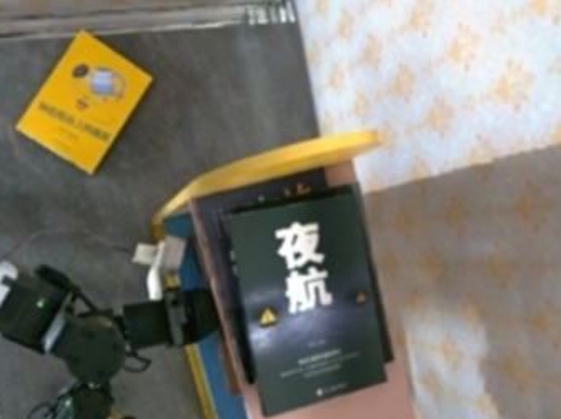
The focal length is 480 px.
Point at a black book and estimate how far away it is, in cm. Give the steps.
Position in the image: (303, 335)
Endpoints: (289, 204), (326, 400)
Size in the image = sqrt((326 - 289)^2 + (400 - 204)^2) = 199 px
Actual size: about 21.0 cm
Depth = focal length * actual size / size in the image = 480 * 21.0 / 199 = 50.7 cm
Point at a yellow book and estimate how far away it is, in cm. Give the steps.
Position in the image: (80, 125)
Endpoints: (53, 151), (118, 54)
Size in the image = sqrt((118 - 53)^2 + (151 - 54)^2) = 117 px
Actual size: about 21.2 cm
Depth = focal length * actual size / size in the image = 480 * 21.2 / 117 = 87.0 cm
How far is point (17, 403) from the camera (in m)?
0.83
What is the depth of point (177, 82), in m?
0.90
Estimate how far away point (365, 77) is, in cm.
80.9
